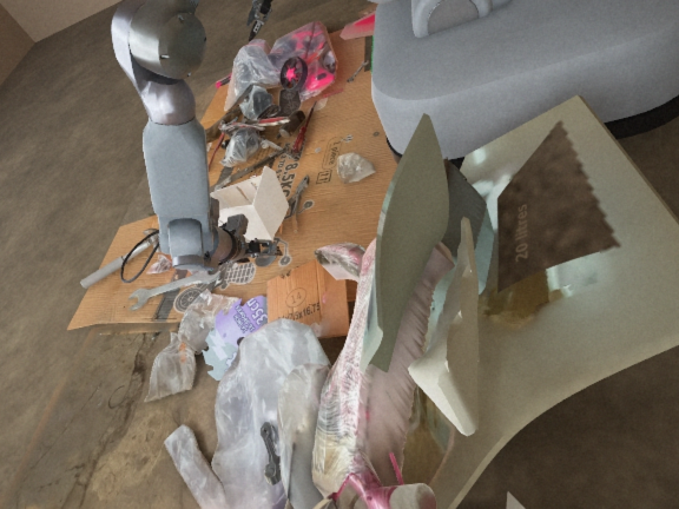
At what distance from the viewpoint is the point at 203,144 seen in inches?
30.08

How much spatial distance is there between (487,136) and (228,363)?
698 mm

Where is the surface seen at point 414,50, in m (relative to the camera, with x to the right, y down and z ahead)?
(0.149, -0.412, 1.008)

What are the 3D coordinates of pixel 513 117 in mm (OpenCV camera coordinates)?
(319, -253, 935)

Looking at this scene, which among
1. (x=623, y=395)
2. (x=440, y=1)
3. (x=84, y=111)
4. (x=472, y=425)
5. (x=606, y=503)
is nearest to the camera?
(x=472, y=425)

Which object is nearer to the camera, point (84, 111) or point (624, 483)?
point (624, 483)

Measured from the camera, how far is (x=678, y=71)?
87.1 centimetres

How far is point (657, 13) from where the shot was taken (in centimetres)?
82.5

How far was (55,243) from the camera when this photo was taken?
1.666 meters

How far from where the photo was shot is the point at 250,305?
1.096 m

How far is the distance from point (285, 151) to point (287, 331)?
26.98 inches

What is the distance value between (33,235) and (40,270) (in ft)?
0.817

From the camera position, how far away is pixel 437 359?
474 mm

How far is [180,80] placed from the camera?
71.1 cm

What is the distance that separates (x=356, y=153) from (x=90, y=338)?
2.834 ft

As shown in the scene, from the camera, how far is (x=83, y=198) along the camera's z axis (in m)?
1.789

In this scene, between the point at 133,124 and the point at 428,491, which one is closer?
the point at 428,491
